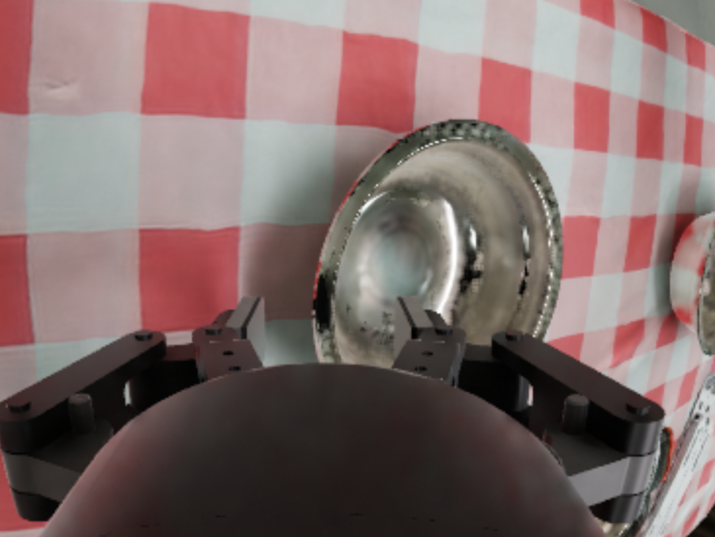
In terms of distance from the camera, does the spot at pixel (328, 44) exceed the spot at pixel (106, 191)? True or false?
true
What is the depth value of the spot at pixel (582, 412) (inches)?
Somewhere near 4.3 inches.
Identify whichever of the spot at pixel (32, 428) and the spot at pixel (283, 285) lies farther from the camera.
the spot at pixel (283, 285)
